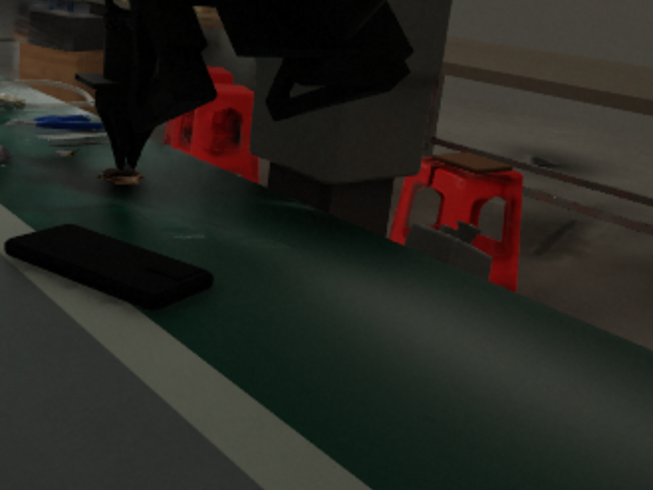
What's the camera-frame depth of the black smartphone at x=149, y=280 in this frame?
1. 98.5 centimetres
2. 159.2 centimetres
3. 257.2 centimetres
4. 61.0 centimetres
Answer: 4
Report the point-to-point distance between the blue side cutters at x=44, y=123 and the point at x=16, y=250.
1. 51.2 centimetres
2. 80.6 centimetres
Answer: 1
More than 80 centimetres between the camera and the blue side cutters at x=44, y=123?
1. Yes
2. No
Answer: 1
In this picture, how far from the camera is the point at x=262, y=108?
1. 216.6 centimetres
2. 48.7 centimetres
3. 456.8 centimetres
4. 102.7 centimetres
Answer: 4
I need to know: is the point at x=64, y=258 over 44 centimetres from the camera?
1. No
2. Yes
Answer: 2
